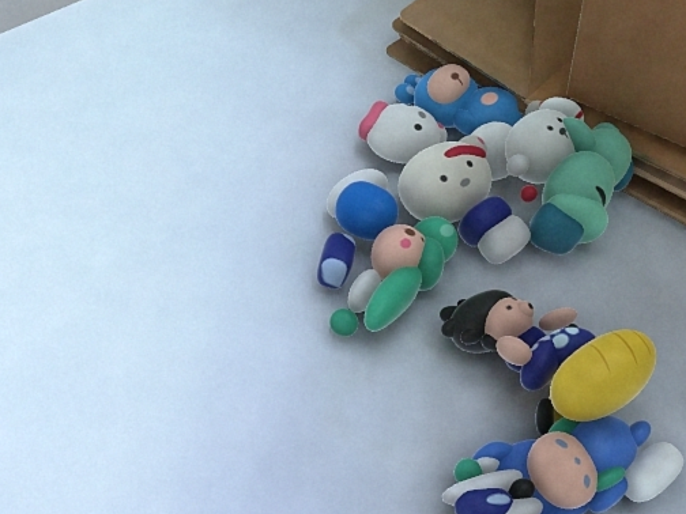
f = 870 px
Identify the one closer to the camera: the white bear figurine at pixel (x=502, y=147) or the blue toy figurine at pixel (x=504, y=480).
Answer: The blue toy figurine
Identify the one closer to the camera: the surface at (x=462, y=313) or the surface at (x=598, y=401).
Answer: The surface at (x=598, y=401)
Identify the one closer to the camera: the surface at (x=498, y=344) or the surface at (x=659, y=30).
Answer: The surface at (x=498, y=344)
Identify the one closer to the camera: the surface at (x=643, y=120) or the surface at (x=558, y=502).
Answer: The surface at (x=558, y=502)
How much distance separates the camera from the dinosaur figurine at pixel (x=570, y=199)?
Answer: 35.5 cm
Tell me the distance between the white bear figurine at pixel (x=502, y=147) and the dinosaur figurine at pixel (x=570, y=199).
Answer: 4.8 cm
